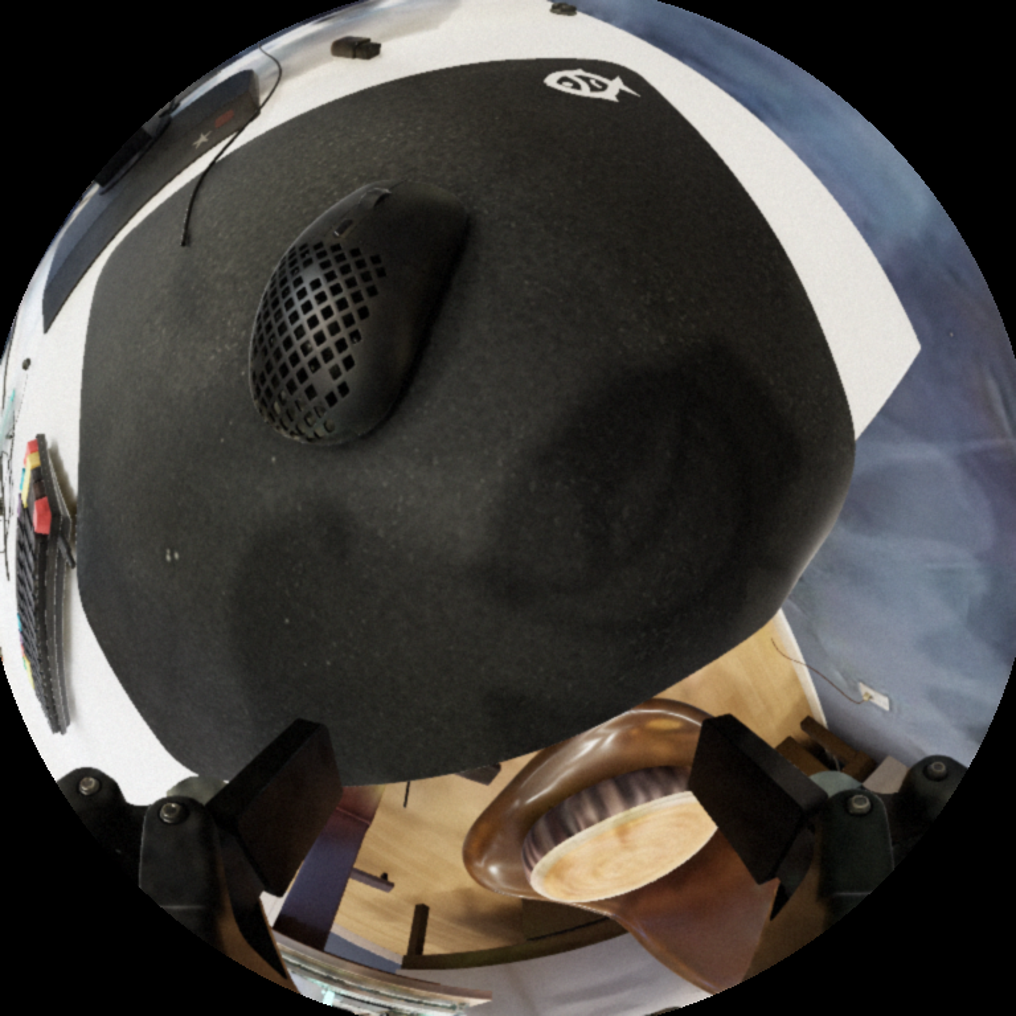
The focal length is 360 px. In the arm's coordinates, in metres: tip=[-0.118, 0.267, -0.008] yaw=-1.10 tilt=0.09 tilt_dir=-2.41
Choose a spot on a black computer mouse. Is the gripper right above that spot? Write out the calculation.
Black computer mouse: pixel (311, 336)
Going straight down, the gripper lands at: (510, 660)
Gap right in the image ≈ -0.060 m
Gap up in the image ≈ 0.110 m
Image right, in the arm's axes = (cos(yaw), sin(yaw)) = (cos(-1.10), sin(-1.10)) = (0.454, -0.891)
Image up, in the arm's axes = (-sin(yaw), cos(yaw)) = (0.891, 0.454)
Move = gap right × image right + gap up × image up = -0.060 × (0.454, -0.891) + 0.110 × (0.891, 0.454) = (0.071, 0.103) m
New position = tip + move = (-0.118, 0.267) + (0.071, 0.103) = (-0.047, 0.370) m
Length of the move = √(0.071² + 0.103²) = 0.125 m
Lined up (within 0.02 m)? 0.125 ≥ 0.02, so no
